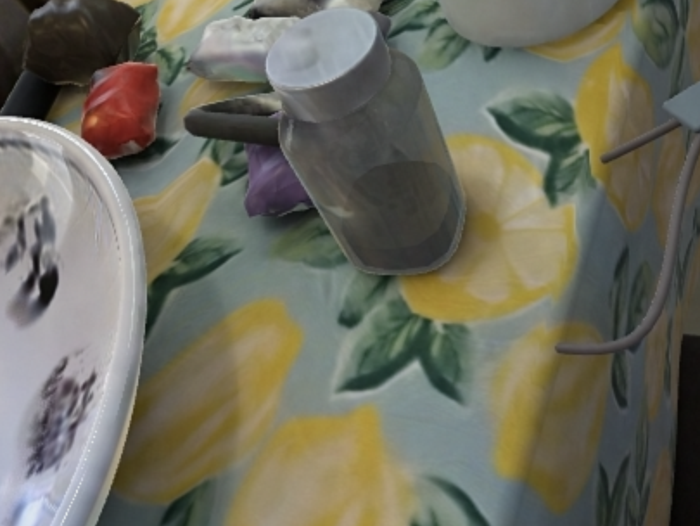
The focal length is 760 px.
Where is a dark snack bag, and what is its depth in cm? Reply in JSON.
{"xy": [99, 44], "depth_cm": 45.5}
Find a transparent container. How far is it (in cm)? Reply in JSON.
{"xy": [410, 192], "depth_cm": 27.4}
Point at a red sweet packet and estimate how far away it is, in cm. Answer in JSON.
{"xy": [130, 97], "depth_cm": 41.9}
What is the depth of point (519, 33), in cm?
36.3
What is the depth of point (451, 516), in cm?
25.0
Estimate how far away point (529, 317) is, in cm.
28.2
